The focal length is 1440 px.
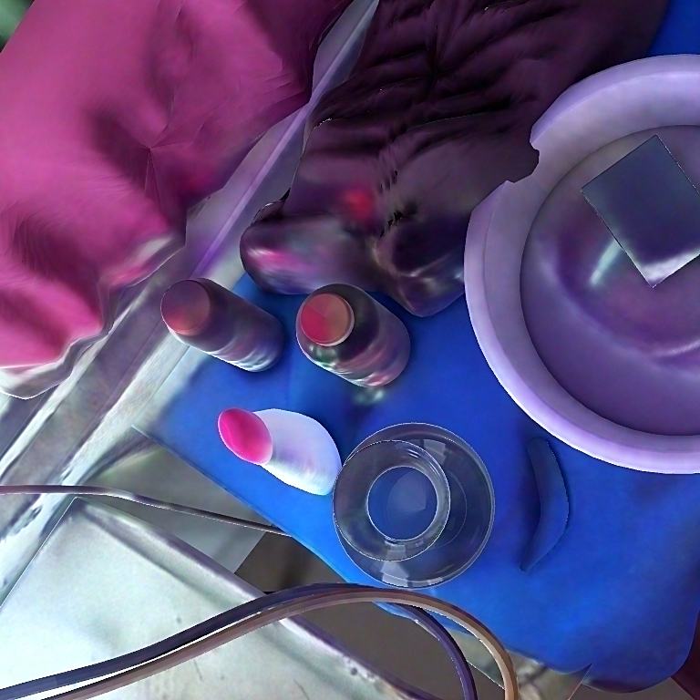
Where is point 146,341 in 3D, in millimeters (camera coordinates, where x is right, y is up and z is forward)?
(-206, 9, 1457)

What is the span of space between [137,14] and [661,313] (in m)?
0.564

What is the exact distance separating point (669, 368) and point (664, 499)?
0.425 ft

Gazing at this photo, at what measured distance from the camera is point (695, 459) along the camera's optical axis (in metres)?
1.246

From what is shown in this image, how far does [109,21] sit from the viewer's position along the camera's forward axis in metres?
1.118

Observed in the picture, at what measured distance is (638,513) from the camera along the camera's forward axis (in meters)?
1.383

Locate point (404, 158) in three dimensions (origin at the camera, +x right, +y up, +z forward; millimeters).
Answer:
(48, 170, 1274)

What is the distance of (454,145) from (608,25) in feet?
0.667

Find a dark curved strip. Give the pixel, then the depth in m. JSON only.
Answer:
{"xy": [544, 469], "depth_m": 1.403}

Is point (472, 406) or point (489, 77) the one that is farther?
point (472, 406)

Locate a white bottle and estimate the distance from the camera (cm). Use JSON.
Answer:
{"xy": [314, 447], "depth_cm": 137.8}

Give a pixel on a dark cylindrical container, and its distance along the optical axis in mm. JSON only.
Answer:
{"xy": [203, 312], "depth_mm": 1296}

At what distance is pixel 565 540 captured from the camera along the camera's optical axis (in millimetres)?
1395

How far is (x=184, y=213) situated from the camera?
139.5 cm

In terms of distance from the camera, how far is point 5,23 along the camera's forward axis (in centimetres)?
125.2

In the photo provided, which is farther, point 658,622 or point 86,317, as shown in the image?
point 658,622

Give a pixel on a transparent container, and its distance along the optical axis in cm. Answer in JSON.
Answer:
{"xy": [444, 506], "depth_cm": 128.5}

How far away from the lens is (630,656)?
4.549 ft

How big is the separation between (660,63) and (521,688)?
23.85 inches

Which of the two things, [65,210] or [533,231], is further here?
[533,231]

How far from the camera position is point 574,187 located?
1.398 m
